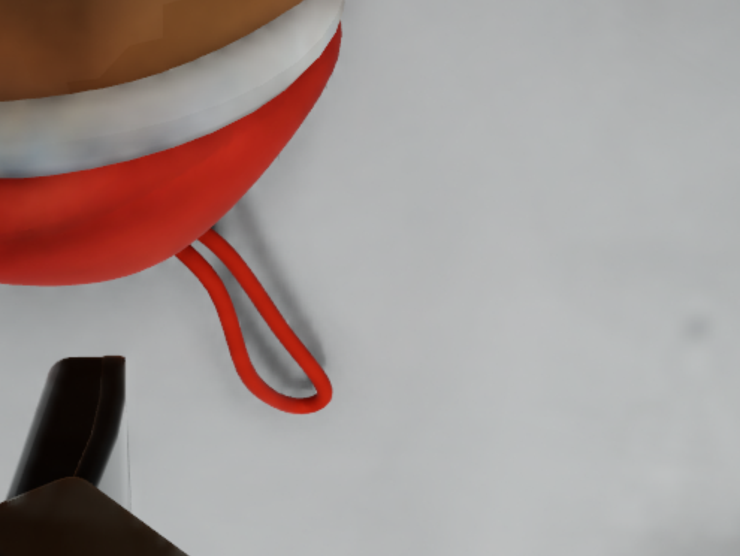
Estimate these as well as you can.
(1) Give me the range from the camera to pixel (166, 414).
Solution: 31.4 cm or so.
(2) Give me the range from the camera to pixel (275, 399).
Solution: 29.7 cm or so.
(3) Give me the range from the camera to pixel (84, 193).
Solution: 23.2 cm or so.
